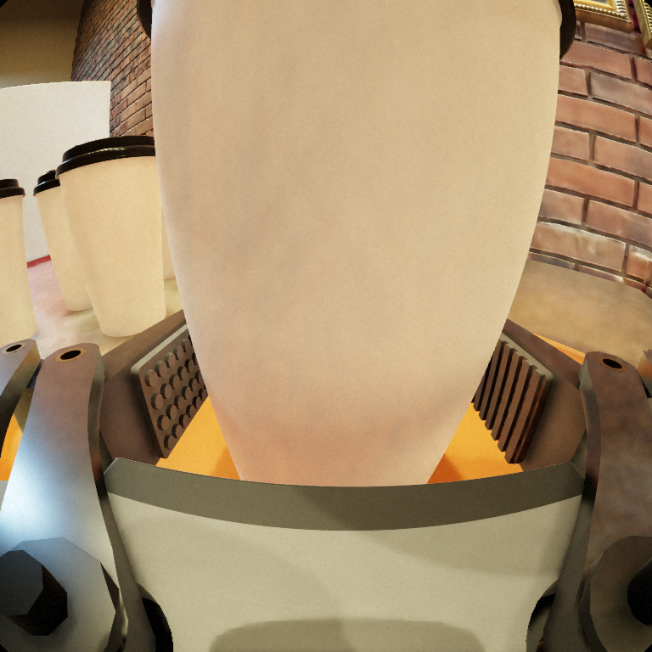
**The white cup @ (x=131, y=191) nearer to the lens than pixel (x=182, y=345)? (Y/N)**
N

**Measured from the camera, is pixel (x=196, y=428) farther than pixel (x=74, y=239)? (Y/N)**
N

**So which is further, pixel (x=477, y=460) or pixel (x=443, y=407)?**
pixel (x=477, y=460)

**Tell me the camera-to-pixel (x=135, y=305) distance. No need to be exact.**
20 cm

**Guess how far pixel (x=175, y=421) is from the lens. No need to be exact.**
6 cm

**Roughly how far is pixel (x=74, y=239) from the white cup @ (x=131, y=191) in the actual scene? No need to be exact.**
6 cm

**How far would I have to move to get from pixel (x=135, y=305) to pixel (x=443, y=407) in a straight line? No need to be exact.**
23 cm

